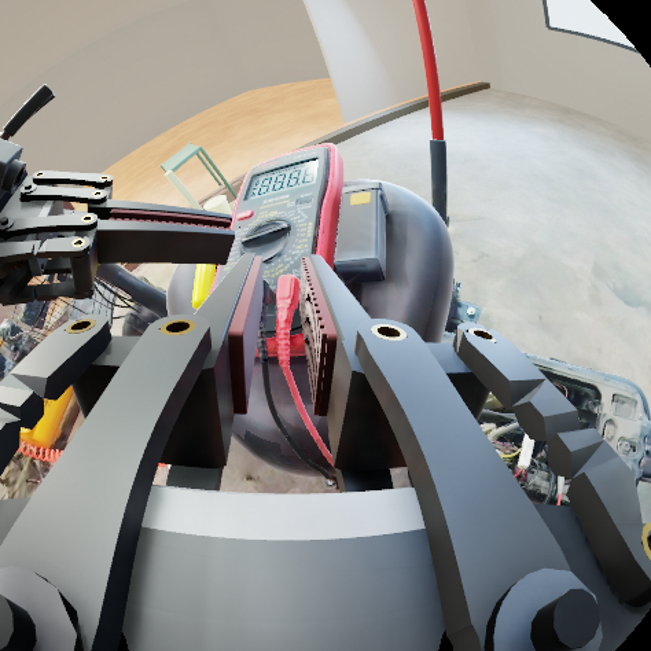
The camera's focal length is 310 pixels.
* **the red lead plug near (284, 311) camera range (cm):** 16.0
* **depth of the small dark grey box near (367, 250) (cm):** 17.9
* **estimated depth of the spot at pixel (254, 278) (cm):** 9.2
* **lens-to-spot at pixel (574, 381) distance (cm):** 30.6
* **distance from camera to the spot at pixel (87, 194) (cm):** 12.4
